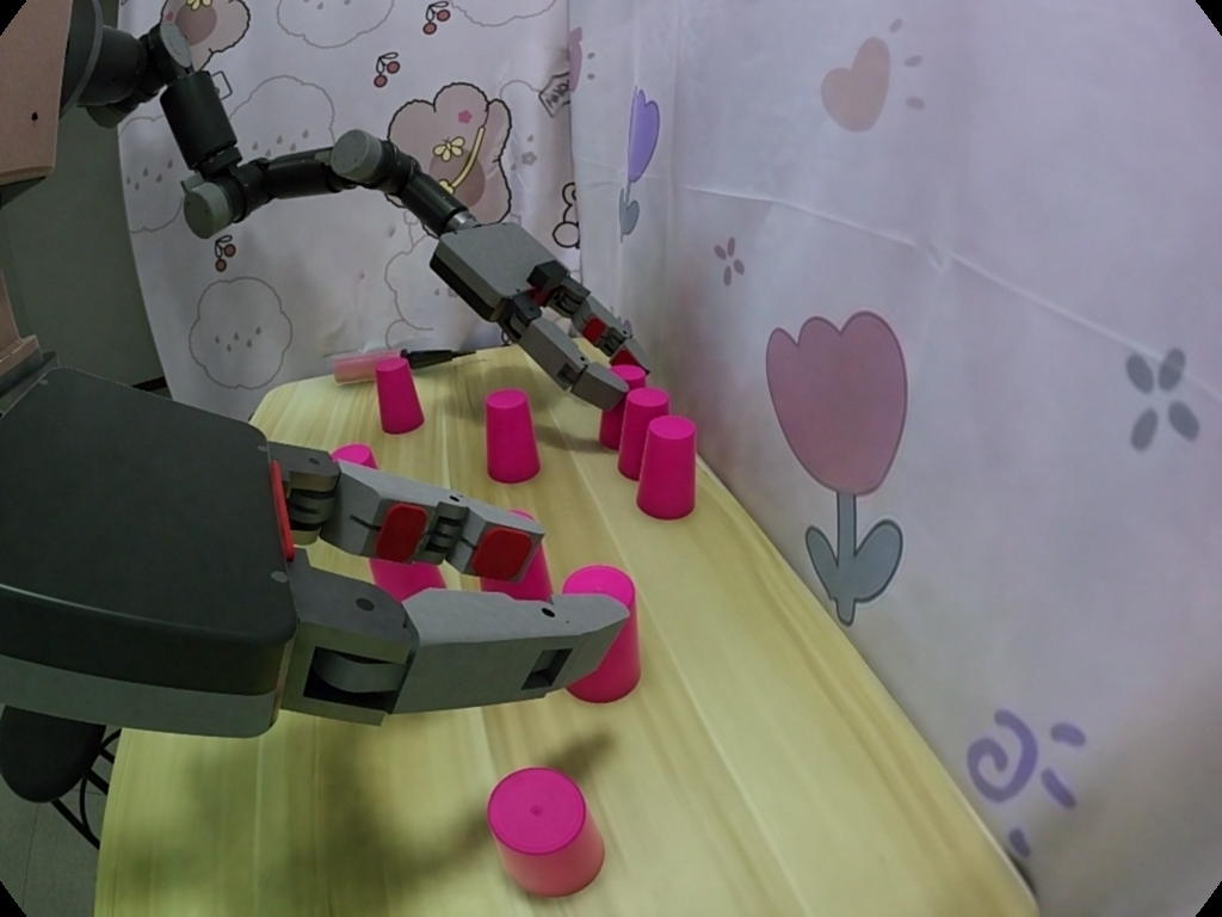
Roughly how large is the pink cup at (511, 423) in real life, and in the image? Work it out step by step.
True span ≈ 9.8 cm
Edge pixels: (510, 389), (514, 483)
Apparent span = √((514 - 510)² + (483 - 389)²) = 94 px
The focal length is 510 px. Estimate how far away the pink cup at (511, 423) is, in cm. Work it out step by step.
Distance from the camera = focal length · true span / apparent span = 510 · 9.8 / 94 = 53.2 cm
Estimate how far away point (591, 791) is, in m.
0.264
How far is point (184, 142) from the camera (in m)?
0.411
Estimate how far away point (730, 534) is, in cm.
46.4
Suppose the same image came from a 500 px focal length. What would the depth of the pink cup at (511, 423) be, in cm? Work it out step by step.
Distance from the camera = focal length · true span / apparent span = 500 · 9.8 / 94 = 52.1 cm
